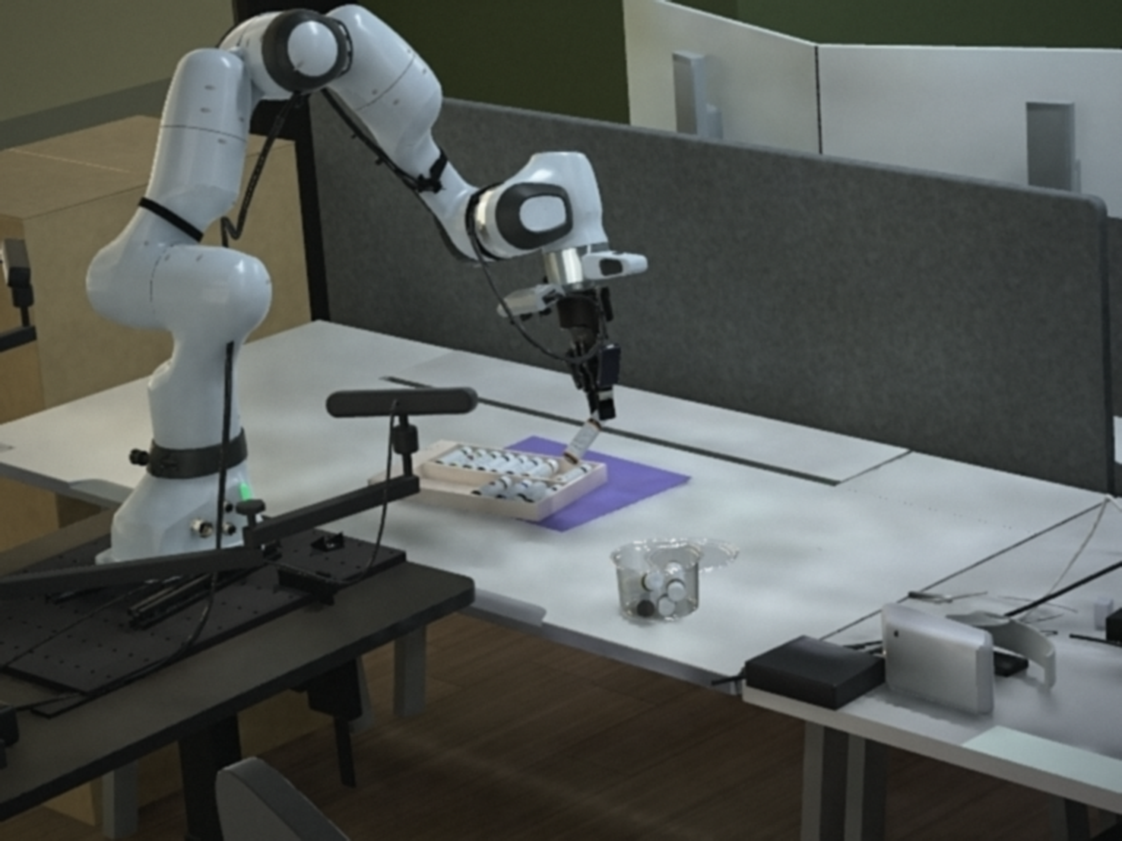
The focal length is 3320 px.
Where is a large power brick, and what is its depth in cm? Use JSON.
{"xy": [833, 675], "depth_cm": 384.3}
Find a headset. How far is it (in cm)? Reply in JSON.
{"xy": [963, 663], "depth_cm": 377.3}
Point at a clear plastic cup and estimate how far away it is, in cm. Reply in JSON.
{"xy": [662, 599], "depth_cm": 411.1}
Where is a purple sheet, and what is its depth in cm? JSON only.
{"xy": [621, 472], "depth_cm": 467.6}
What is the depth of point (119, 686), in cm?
390.3
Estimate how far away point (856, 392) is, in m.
4.76
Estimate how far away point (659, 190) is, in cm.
492.5
